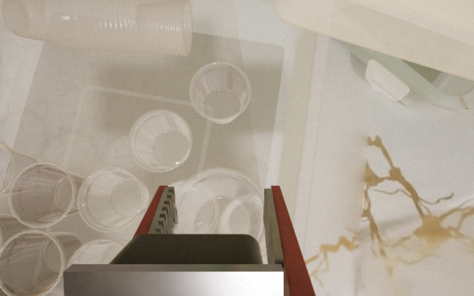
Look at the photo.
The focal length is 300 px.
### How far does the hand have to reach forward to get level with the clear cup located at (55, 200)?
8.3 centimeters

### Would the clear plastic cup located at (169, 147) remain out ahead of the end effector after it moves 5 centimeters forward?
Yep

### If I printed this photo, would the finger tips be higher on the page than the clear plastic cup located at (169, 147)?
Nope

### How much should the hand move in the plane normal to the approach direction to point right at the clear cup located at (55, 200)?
13.8 centimeters to the left and 6.3 centimeters down

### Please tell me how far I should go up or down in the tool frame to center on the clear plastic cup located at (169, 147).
2.8 centimeters down

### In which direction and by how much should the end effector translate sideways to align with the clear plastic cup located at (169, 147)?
4.8 centimeters to the left

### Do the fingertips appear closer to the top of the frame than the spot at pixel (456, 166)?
Nope

